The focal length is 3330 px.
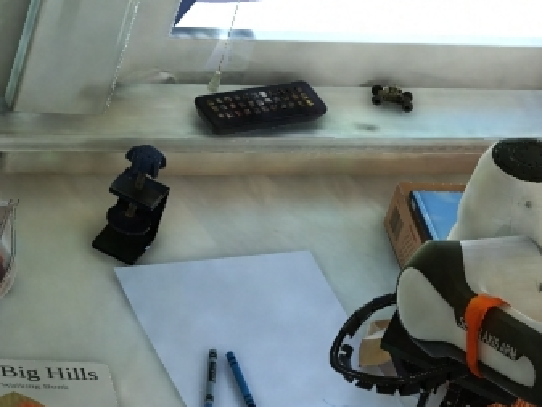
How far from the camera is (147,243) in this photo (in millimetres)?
3256

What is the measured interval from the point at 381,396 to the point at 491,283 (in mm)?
390

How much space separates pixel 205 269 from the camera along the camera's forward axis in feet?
10.658

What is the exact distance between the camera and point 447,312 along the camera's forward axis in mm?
2791

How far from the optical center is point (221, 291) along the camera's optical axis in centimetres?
323.2

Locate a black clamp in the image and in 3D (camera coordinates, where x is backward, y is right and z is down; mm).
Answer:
[143, 205], at (-3195, -122, 2)

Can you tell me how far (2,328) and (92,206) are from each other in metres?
0.220

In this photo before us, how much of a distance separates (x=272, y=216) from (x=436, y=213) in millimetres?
167

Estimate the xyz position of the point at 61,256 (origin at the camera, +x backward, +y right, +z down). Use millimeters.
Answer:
(-3217, -202, 51)

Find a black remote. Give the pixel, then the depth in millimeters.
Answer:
(222, 118), 3295 millimeters

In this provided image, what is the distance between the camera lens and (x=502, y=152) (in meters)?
2.879

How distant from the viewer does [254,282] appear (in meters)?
3.256

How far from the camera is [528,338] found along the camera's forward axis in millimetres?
2701

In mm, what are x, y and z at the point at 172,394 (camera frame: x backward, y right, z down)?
(-3104, -91, 178)

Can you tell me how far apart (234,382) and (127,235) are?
0.690ft

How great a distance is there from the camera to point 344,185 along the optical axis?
3418mm
